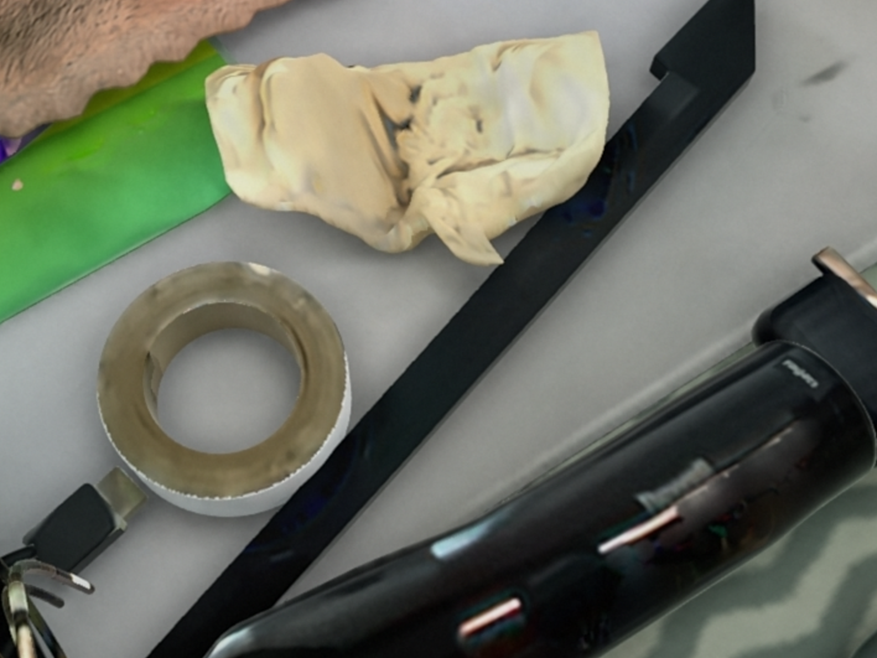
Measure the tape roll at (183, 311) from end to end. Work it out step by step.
Actual size ≈ 5.6 cm
Opposite edges: (136, 474), (314, 296)
Apparent size = √((314 - 136)² + (474 - 296)²) = 252 px
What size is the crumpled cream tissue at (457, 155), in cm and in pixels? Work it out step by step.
Actual size ≈ 8.7 cm
Opposite edges: (225, 174), (604, 143)
Apparent size = √((604 - 225)² + (174 - 143)²) = 380 px
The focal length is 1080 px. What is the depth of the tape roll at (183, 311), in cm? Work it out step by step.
Distance from the camera = focal length × actual size / apparent size = 1080 × 5.6 / 252 = 24.0 cm
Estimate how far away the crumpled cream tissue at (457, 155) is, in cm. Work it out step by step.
Distance from the camera = focal length × actual size / apparent size = 1080 × 8.7 / 380 = 24.7 cm
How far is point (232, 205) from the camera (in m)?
0.271
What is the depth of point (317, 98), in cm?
24.9
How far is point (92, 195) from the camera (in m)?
0.272
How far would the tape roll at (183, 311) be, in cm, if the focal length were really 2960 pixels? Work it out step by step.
Distance from the camera = focal length × actual size / apparent size = 2960 × 5.6 / 252 = 65.8 cm
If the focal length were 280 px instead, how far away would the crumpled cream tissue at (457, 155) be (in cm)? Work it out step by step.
Distance from the camera = focal length × actual size / apparent size = 280 × 8.7 / 380 = 6.4 cm
